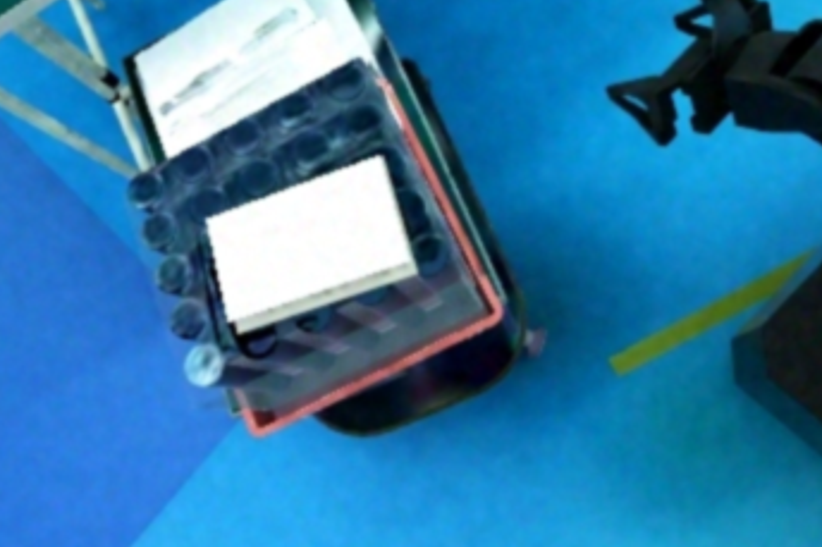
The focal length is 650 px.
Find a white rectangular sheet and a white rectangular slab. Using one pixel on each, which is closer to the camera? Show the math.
White rectangular sheet: pixel (247, 27), depth ≈ 100.7 cm
White rectangular slab: pixel (354, 290), depth ≈ 73.2 cm
Comparison: 73.2 < 100.7
Answer: white rectangular slab
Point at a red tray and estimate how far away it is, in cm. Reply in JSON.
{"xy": [266, 419], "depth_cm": 93.5}
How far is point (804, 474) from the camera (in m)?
1.232
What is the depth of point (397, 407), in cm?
131.9
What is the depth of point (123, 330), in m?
1.619
